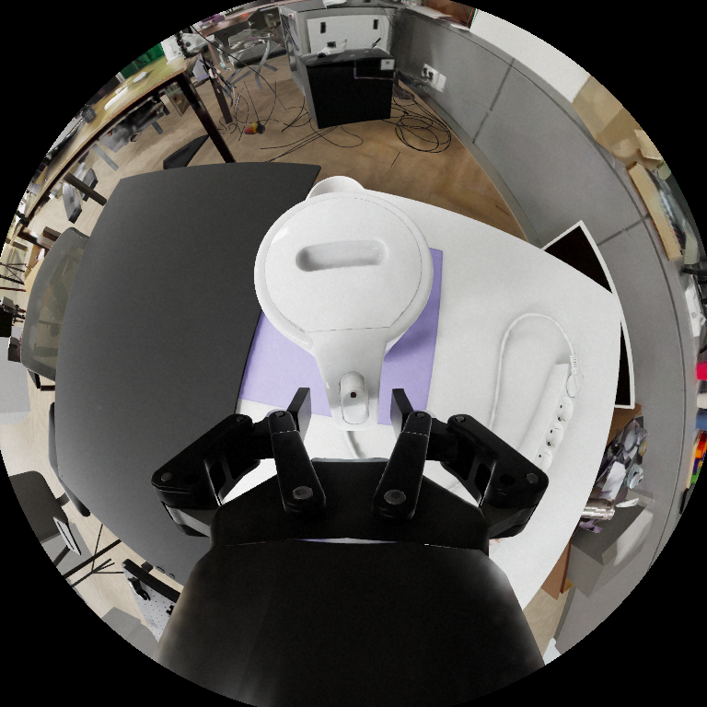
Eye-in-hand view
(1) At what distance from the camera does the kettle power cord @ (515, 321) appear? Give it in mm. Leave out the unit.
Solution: 314
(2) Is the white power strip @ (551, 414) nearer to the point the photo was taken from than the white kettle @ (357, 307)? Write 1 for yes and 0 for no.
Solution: 0
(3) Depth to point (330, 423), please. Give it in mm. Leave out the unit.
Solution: 324
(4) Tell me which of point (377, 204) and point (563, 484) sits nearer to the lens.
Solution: point (377, 204)
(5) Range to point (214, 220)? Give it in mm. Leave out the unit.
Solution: 336
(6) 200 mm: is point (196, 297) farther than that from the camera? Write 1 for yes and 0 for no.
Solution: 1
